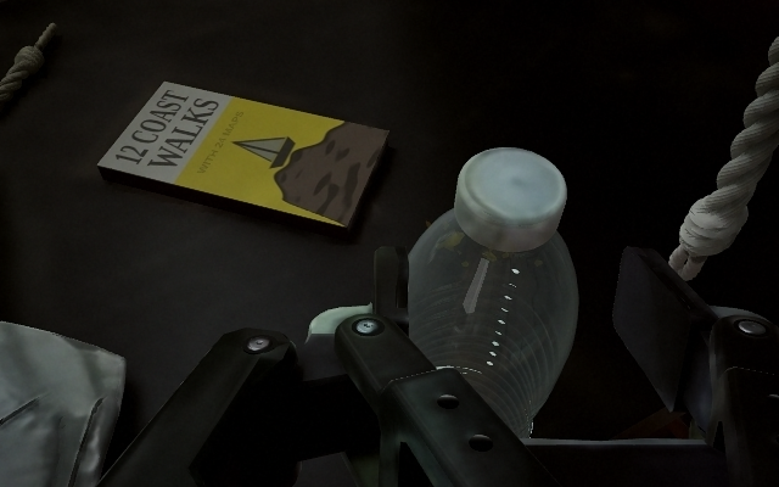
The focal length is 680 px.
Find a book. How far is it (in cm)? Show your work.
Location: (149, 155)
Edge pixels: (127, 126), (371, 186)
Apparent size = sqrt((371 - 127)^2 + (186 - 126)^2) = 251 px
True size: about 17.6 cm
Distance = focal length * true size / apparent size = 680 * 17.6 / 251 = 47.7 cm
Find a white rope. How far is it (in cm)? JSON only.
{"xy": [713, 223], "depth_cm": 22.9}
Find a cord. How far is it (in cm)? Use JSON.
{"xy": [24, 63], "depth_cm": 51.2}
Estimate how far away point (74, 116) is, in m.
0.495
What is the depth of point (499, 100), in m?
0.515
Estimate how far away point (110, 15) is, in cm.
57.6
